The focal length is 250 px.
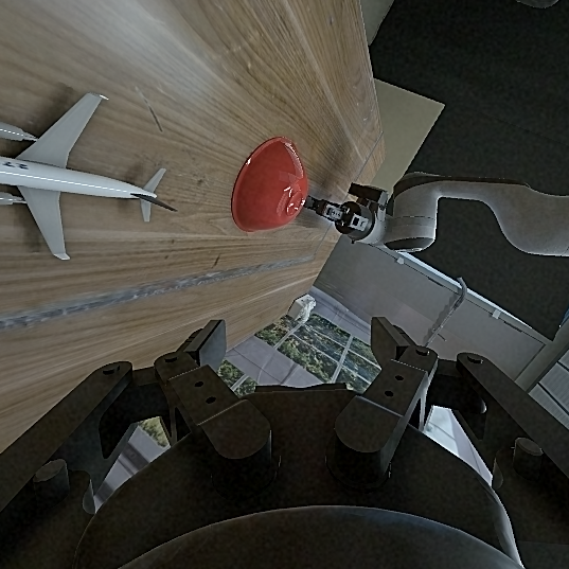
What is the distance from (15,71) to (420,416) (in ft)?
0.875

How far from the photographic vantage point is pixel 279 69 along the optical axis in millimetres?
272

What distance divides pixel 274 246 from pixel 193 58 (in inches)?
14.73

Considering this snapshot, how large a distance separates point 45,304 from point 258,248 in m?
0.312

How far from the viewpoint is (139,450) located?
0.451m

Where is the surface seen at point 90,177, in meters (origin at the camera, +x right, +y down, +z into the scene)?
(-0.137, -0.083, 0.194)

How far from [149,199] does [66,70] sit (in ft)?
0.298

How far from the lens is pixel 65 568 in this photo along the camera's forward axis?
5.6cm

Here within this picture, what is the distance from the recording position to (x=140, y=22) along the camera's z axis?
168mm

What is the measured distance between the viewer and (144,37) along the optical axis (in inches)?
6.88

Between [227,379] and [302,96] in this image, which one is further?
[227,379]

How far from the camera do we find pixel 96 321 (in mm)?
312

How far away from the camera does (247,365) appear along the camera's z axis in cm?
70.1

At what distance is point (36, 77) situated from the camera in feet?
0.513

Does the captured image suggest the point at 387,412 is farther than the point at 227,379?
No

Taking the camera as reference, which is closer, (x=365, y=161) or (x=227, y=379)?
(x=227, y=379)

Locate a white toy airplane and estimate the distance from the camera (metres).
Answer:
(45,155), 0.175 metres

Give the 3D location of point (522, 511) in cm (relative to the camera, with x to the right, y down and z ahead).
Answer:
(5.3, 4.8, 5.2)

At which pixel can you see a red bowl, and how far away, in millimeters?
(273,180), 336 millimeters
